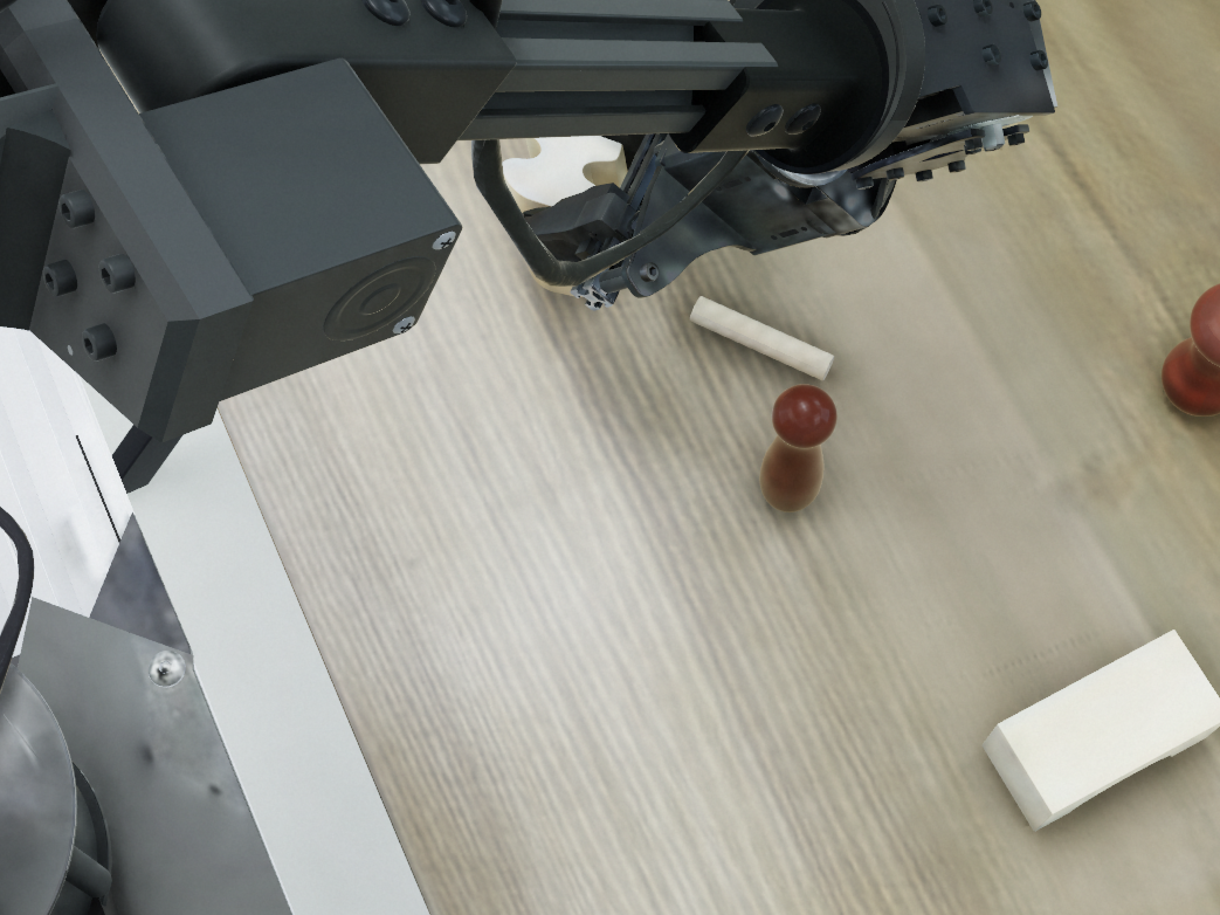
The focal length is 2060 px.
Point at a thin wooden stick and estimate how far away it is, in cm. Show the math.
Location: (758, 332)
Opposite edges: (693, 307), (829, 368)
Span in the image = √((829 − 693)² + (368 − 307)²) = 149 px
Actual span ≈ 4.8 cm
Distance = focal length × actual span ÷ span in the image = 2060 × 4.8 ÷ 149 = 66.4 cm
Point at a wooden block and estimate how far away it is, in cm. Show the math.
Location: (1080, 743)
Opposite edges: (1005, 783), (1203, 675)
Span in the image = √((1203 − 1005)² + (783 − 675)²) = 226 px
Actual span ≈ 6.5 cm
Distance = focal length × actual span ÷ span in the image = 2060 × 6.5 ÷ 226 = 59.2 cm
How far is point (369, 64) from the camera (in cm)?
32.6
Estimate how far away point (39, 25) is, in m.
0.294
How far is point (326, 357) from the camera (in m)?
0.314
